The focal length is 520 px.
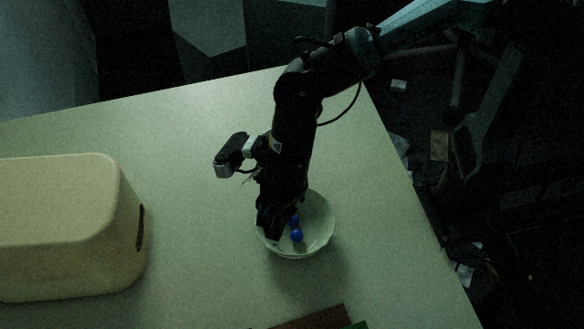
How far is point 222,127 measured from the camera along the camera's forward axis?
97.8 centimetres

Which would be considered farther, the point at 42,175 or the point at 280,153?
the point at 42,175

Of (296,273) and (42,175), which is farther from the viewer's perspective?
(296,273)

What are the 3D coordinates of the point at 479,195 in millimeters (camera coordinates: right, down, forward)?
(278, 45, 768)

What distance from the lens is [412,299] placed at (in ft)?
2.558

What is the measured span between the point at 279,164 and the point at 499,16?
30.5 centimetres

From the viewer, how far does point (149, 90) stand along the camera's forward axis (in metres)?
2.061

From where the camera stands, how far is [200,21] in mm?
1418

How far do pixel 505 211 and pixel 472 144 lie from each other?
0.188 metres

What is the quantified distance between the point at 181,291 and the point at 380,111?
1.356 metres

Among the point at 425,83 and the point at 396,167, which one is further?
the point at 425,83

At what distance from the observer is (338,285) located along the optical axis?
0.794m

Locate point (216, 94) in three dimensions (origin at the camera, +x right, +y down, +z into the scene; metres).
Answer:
(-0.149, -0.139, 1.027)

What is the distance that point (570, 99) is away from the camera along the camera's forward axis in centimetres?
201.0

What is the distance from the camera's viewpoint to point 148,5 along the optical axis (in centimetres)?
219.3

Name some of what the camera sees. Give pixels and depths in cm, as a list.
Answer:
- cream bin [53, 220]: 69.7 cm

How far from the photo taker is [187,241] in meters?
0.840

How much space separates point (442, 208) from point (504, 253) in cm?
13.1
